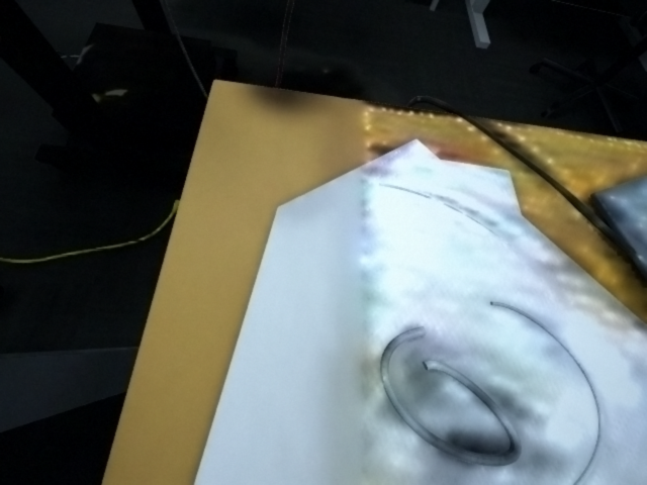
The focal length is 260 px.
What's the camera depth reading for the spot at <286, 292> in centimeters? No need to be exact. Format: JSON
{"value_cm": 18}
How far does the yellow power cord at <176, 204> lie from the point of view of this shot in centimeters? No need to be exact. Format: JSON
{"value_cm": 97}
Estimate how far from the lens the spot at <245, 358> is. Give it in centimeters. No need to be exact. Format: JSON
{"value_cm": 17}
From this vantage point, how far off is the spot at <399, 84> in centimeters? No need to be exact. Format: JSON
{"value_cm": 140}
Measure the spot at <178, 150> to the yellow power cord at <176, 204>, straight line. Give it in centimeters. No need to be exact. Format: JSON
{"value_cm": 20}
